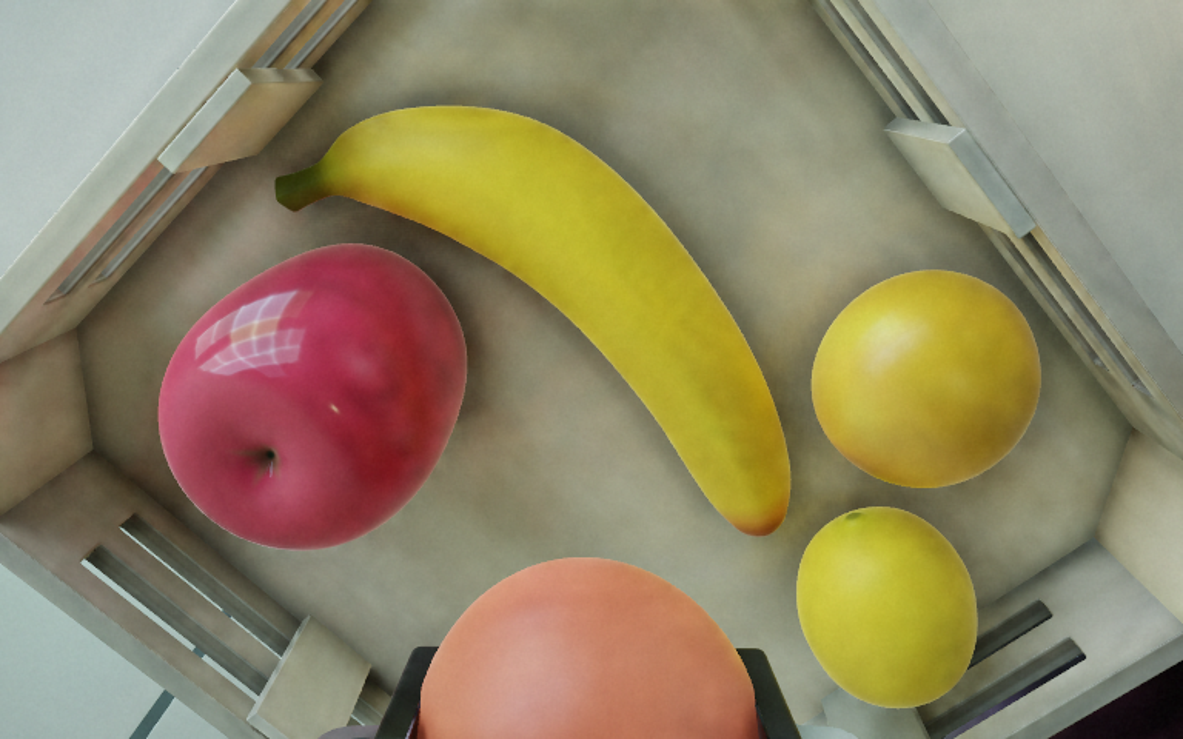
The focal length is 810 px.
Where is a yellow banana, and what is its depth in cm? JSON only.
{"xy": [529, 183], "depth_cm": 20.8}
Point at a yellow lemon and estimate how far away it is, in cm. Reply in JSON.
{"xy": [908, 613], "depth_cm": 22.9}
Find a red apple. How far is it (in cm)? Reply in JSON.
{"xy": [327, 347], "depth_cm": 19.5}
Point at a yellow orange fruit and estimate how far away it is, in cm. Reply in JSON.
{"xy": [915, 377], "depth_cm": 20.4}
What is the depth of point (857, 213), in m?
0.243
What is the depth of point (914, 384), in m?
0.205
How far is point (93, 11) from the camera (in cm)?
23.4
